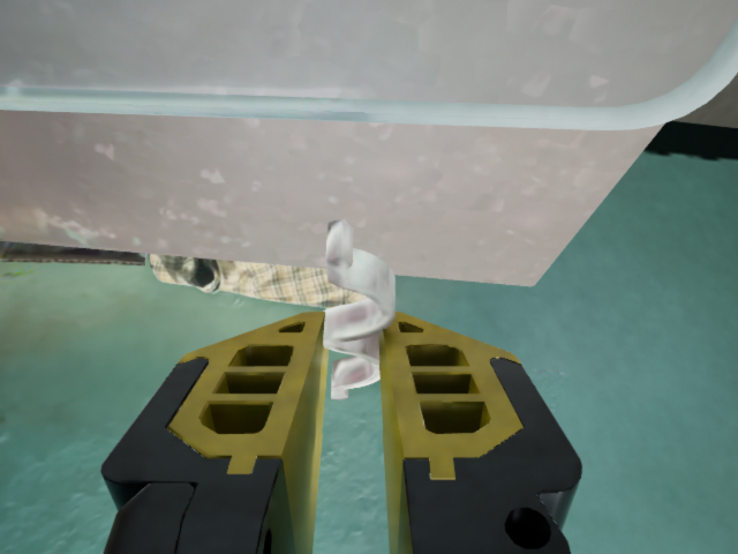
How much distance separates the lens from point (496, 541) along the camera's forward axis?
83 millimetres

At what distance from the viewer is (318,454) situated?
0.143 meters

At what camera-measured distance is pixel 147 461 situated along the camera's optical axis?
92 millimetres

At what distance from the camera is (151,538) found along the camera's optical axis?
0.257ft

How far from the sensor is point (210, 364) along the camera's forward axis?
0.122 metres

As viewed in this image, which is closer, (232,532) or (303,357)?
(232,532)

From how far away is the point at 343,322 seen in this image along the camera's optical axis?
0.145 m

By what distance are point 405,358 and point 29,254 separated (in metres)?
0.767

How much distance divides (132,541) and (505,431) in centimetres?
5.5

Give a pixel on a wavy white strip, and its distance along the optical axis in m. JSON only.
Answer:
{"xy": [369, 272], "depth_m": 0.125}

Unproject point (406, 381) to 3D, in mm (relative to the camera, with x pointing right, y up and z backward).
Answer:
(7, -19, -116)

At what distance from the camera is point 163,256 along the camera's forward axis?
78.9 cm

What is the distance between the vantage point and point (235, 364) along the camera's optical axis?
126mm

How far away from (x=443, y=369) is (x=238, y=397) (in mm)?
37

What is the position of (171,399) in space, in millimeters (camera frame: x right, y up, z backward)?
(-33, -21, -109)

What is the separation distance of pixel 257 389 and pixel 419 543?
4.9 centimetres

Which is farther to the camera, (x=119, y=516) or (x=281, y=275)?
(x=281, y=275)
